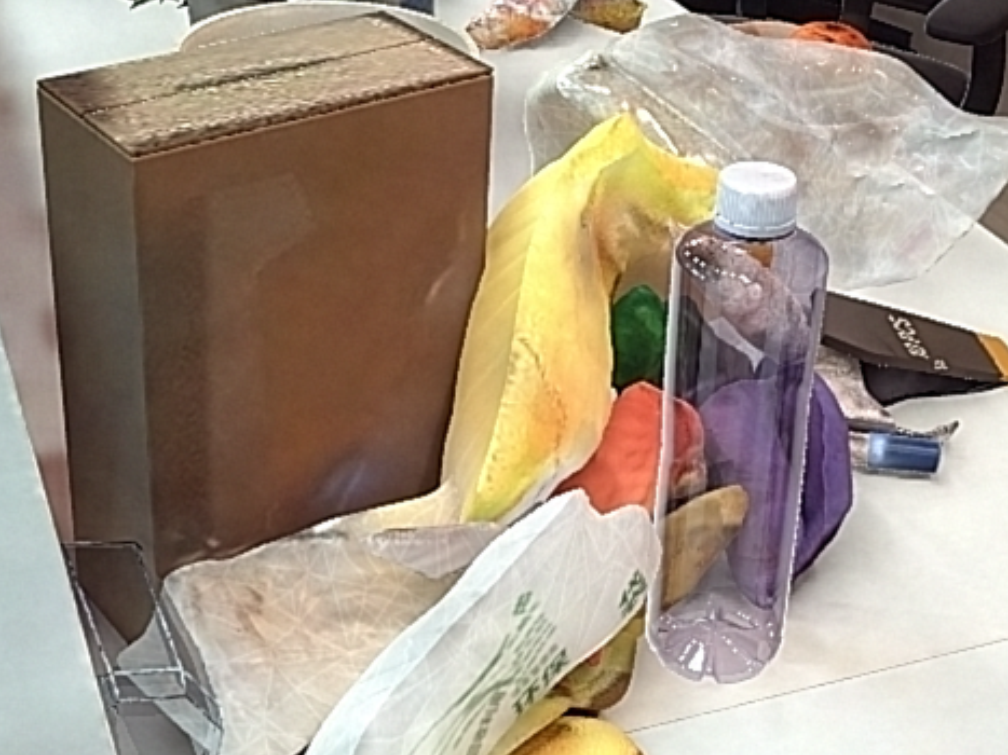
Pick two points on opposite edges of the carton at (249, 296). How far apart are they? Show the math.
True span ≈ 18.3 cm
Endpoints: (56, 313), (481, 277)
Span in the image = √((481 - 56)² + (313 - 277)²) = 427 px
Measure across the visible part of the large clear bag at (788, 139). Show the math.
True span ≈ 22.9 cm
Endpoints: (606, 53), (971, 226)
Span in the image = √((971 - 606)² + (226 - 53)²) = 404 px
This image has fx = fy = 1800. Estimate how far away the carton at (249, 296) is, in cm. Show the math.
Depth = focal length × true span / span in the image = 1800 × 18.3 / 427 = 77.1 cm
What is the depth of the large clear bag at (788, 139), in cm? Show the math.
Depth = focal length × true span / span in the image = 1800 × 22.9 / 404 = 102.0 cm
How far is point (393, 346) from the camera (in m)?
0.786
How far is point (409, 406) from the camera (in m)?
0.807
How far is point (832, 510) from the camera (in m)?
0.859
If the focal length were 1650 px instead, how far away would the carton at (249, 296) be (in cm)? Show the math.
Depth = focal length × true span / span in the image = 1650 × 18.3 / 427 = 70.7 cm
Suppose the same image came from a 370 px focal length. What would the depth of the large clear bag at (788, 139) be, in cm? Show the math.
Depth = focal length × true span / span in the image = 370 × 22.9 / 404 = 21.0 cm
